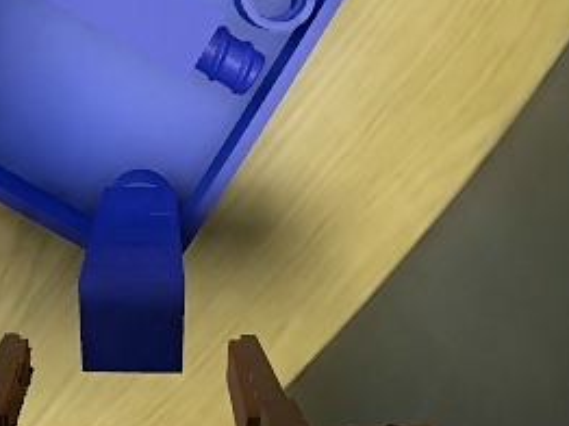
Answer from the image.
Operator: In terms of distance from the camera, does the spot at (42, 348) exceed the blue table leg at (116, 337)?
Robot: yes
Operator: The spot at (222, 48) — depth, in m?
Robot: 0.248 metres
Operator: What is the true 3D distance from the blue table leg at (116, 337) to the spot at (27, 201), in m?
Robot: 0.110 metres
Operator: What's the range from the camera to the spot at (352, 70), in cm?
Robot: 29.4 centimetres
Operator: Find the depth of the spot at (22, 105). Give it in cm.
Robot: 26.4 centimetres
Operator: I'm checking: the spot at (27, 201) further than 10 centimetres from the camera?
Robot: yes
